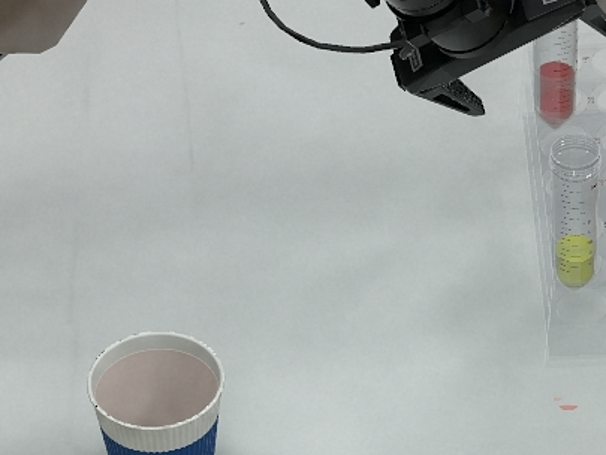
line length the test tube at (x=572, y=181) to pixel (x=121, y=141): 0.34 meters
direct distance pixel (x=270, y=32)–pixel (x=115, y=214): 0.20 meters
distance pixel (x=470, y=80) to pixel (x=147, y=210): 0.23 meters
